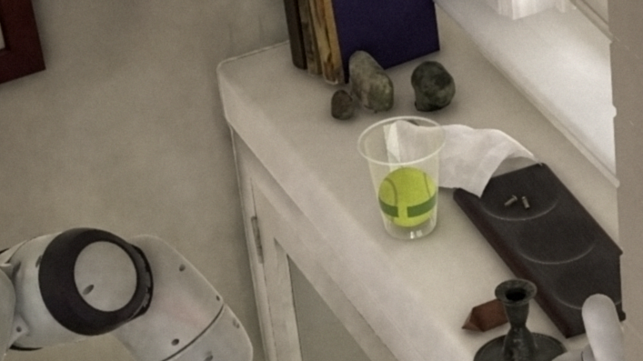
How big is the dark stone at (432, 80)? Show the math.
Physical span ≈ 5.7 cm
Edges: (429, 61), (437, 110)
Apparent span = √((437 - 429)² + (110 - 61)²) = 50 px
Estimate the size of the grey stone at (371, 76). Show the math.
Physical span ≈ 6.7 cm
Edges: (371, 57), (371, 112)
Apparent span = 112 - 57 = 55 px
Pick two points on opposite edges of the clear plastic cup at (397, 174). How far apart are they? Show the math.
Physical span ≈ 12.9 cm
Edges: (390, 234), (404, 116)
Apparent span = √((404 - 390)² + (234 - 116)²) = 119 px
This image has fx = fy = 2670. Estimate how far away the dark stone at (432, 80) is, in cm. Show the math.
Distance from the camera = focal length × physical span / apparent span = 2670 × 5.7 / 50 = 304.4 cm
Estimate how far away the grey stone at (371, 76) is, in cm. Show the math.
Distance from the camera = focal length × physical span / apparent span = 2670 × 6.7 / 55 = 325.3 cm
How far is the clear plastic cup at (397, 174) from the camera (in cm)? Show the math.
Distance from the camera = focal length × physical span / apparent span = 2670 × 12.9 / 119 = 289.4 cm
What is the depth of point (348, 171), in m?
3.043
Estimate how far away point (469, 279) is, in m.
2.853
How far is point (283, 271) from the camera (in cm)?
334.8
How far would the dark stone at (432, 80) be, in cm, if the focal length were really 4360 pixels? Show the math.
Distance from the camera = focal length × physical span / apparent span = 4360 × 5.7 / 50 = 497.0 cm
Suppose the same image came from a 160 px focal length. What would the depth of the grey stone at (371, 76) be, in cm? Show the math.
Distance from the camera = focal length × physical span / apparent span = 160 × 6.7 / 55 = 19.5 cm
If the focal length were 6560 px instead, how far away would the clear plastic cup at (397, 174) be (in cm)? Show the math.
Distance from the camera = focal length × physical span / apparent span = 6560 × 12.9 / 119 = 711.1 cm
